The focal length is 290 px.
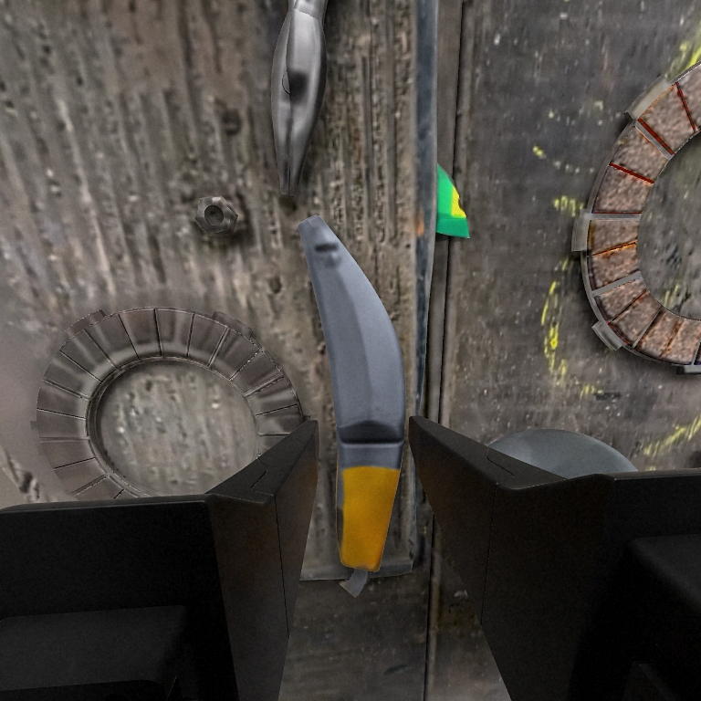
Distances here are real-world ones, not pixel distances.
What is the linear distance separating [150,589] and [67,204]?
113 mm

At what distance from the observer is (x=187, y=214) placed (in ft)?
0.306

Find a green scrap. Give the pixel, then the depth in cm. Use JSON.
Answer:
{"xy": [445, 219], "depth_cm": 9.9}

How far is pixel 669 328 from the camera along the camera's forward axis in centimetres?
11.1

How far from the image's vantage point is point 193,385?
0.352ft

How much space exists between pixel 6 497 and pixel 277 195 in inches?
6.19

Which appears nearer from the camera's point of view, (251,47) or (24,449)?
(251,47)

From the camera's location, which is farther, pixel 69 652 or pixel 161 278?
pixel 161 278

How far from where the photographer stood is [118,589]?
35 millimetres

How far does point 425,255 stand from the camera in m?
0.099

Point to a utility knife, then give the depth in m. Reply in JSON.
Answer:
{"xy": [375, 360], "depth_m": 0.093}

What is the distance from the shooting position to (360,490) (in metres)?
0.106

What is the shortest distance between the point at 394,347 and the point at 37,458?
5.59 inches

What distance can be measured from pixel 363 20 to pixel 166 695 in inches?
5.65

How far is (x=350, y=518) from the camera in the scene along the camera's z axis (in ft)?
0.358

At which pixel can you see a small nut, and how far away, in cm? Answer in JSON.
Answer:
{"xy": [204, 204], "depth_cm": 8.9}

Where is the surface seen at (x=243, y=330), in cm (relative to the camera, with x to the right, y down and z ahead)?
(-3.7, -0.7, 10.1)

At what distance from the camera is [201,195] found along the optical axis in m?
0.092

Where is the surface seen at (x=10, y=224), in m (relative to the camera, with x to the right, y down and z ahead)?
(-0.107, -0.040, 0.092)

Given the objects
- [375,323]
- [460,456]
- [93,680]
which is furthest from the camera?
[375,323]

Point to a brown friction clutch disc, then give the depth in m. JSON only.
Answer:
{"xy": [608, 271], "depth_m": 0.105}
